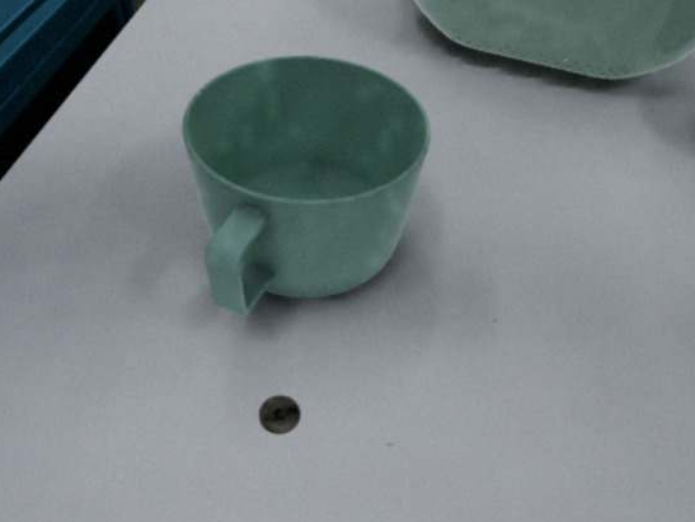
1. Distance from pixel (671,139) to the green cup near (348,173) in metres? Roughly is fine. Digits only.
0.26
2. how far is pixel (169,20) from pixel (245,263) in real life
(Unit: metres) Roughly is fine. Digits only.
0.33
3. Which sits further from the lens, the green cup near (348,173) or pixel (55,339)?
green cup near (348,173)
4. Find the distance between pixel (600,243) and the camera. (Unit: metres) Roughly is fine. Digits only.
0.37
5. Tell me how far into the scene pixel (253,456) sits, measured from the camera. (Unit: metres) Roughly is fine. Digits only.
0.26
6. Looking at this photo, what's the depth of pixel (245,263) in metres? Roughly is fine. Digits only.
0.30
